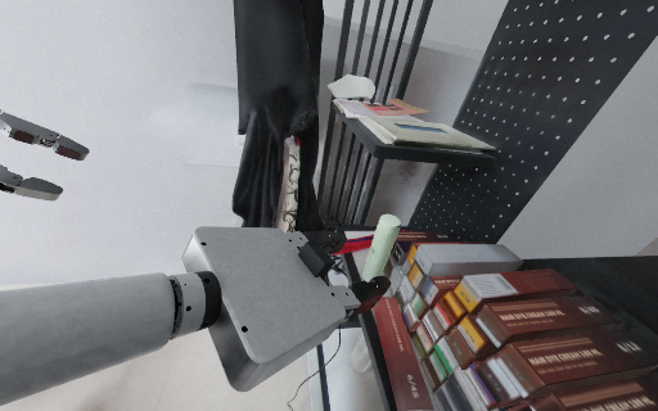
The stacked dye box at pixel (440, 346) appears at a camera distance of 360mm.
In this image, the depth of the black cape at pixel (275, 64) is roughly 694mm.
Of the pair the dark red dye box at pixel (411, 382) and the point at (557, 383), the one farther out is the dark red dye box at pixel (411, 382).
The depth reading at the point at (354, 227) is 730mm.
